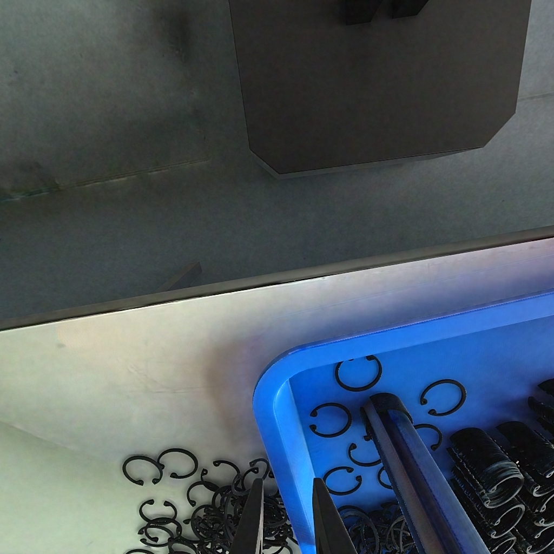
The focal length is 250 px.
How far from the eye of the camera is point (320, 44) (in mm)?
523

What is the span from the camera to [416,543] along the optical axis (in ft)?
0.428

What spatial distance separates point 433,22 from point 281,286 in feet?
2.296

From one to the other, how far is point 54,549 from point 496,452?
437 mm

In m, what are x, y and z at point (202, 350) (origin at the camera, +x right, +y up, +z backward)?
(-0.057, -0.056, -0.192)

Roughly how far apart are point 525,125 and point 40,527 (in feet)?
4.500

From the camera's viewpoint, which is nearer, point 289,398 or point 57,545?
point 289,398

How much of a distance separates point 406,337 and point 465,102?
0.678m

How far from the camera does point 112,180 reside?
83.2 centimetres

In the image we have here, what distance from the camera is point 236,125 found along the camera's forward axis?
78.8cm

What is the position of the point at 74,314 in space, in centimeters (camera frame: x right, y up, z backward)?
(-15.2, -2.8, -18.8)

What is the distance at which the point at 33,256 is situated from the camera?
0.906 meters

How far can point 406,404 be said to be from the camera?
0.207m

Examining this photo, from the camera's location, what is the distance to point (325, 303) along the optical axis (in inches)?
7.15

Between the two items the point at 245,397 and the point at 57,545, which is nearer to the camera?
the point at 245,397

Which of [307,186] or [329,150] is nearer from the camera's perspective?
[329,150]

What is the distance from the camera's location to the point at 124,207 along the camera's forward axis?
858 mm
